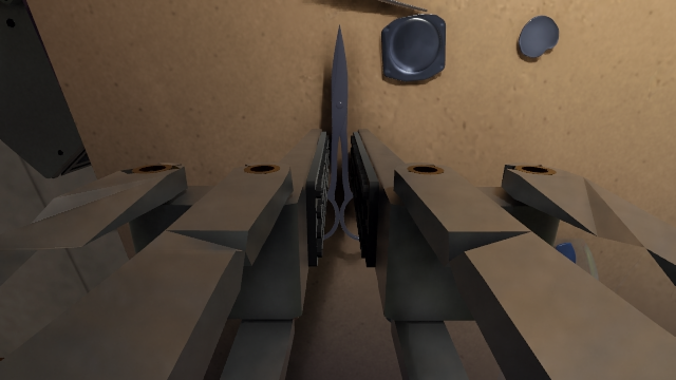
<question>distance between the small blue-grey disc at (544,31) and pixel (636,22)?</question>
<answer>Measured in 3D, the distance from the small blue-grey disc at (544,31) to pixel (636,22) is 3.8 centimetres.</answer>
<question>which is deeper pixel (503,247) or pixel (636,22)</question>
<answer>Of pixel (503,247) and pixel (636,22), the more distant from the viewpoint is pixel (636,22).</answer>
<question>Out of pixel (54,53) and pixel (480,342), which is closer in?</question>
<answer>Of pixel (54,53) and pixel (480,342), the lower depth value goes to pixel (54,53).</answer>
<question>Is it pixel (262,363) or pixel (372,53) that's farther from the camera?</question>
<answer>Looking at pixel (262,363) and pixel (372,53), the one further back is pixel (372,53).</answer>
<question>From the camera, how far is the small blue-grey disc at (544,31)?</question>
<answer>The scene depth at the small blue-grey disc at (544,31) is 12.8 centimetres.</answer>
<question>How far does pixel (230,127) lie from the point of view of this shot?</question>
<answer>In camera coordinates, pixel (230,127) has a depth of 14.2 centimetres.</answer>
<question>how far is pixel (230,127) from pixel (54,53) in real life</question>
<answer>The distance of pixel (54,53) from pixel (230,127) is about 7.6 centimetres.</answer>
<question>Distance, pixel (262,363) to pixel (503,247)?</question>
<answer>The 3D distance between pixel (262,363) and pixel (503,247) comes to 4.0 centimetres.</answer>
